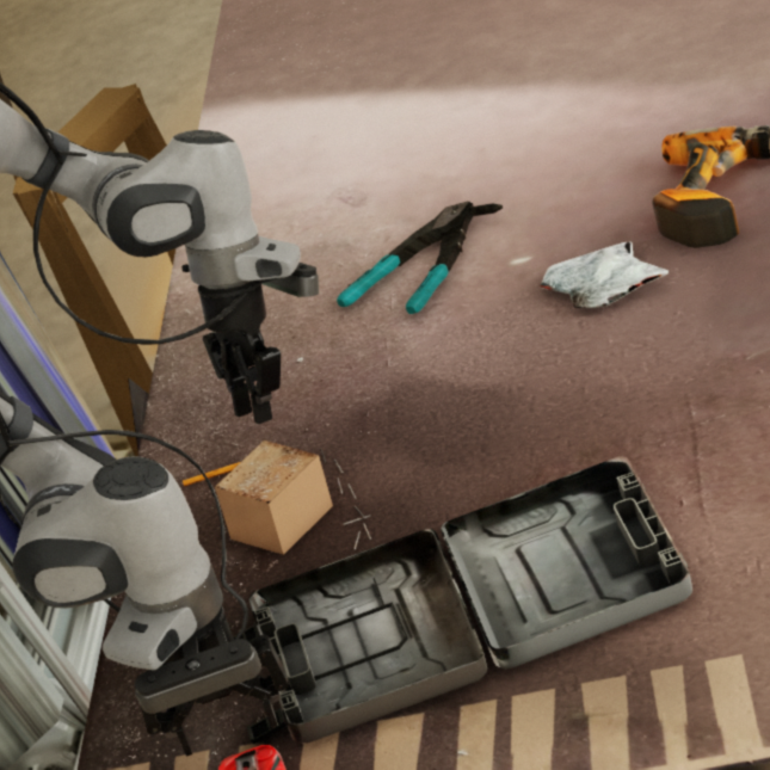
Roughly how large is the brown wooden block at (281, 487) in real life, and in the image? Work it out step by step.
Real size ≈ 15.0 cm
Endpoints: (230, 539), (314, 455)
Size in pixels = √((314 − 230)² + (539 − 455)²) = 119 px
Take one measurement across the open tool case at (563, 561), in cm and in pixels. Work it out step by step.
Real size ≈ 24.2 cm
Endpoints: (468, 599), (663, 523)
Size in pixels = √((663 − 468)² + (599 − 523)²) = 209 px
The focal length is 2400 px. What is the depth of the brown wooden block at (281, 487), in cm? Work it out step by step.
Depth = focal length × real size ÷ size in pixels = 2400 × 15.0 ÷ 119 = 302.5 cm
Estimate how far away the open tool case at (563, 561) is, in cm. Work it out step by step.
Depth = focal length × real size ÷ size in pixels = 2400 × 24.2 ÷ 209 = 277.9 cm
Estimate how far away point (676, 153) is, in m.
3.49
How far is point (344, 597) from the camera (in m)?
2.81
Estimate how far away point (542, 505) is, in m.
2.87
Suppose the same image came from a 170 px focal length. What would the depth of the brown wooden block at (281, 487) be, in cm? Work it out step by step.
Depth = focal length × real size ÷ size in pixels = 170 × 15.0 ÷ 119 = 21.4 cm
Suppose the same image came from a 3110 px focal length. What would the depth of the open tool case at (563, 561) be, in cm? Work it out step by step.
Depth = focal length × real size ÷ size in pixels = 3110 × 24.2 ÷ 209 = 360.1 cm
